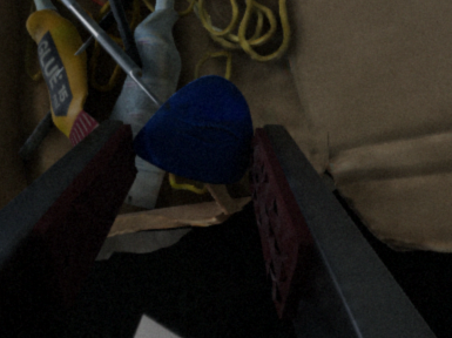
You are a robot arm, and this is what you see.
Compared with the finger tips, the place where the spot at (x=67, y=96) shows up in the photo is higher.
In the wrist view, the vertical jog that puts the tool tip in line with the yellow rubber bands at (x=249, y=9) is 3.7 cm up.
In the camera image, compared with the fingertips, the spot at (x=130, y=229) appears lower.
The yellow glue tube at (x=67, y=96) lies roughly 7.9 cm from the fingertips.
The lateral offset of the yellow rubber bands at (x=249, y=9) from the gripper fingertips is 2.1 cm right.
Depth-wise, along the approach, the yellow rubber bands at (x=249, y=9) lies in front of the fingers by 7.1 cm.
